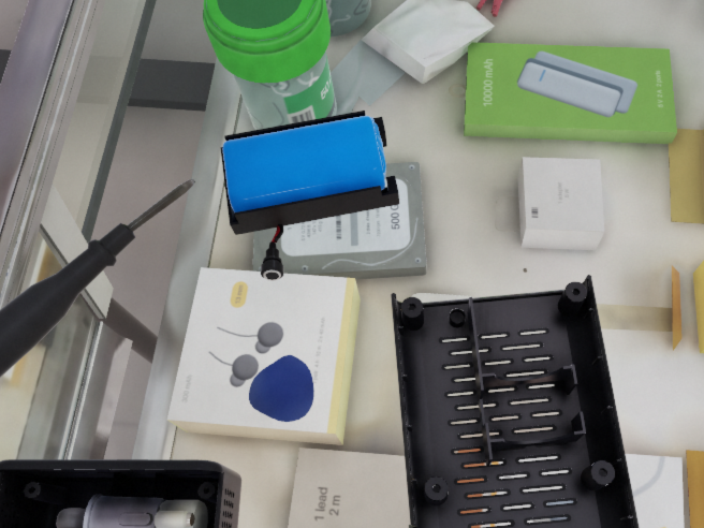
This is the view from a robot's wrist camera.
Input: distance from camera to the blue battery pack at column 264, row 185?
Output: 319 mm.
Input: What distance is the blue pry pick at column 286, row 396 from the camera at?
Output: Somewhere near 302 mm.
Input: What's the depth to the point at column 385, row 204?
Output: It's roughly 333 mm from the lens.
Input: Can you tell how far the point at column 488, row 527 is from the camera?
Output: About 272 mm from the camera.
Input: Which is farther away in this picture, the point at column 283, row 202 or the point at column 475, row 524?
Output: The point at column 283, row 202 is the more distant one.
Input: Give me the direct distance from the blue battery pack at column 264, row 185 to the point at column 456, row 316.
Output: ~101 mm
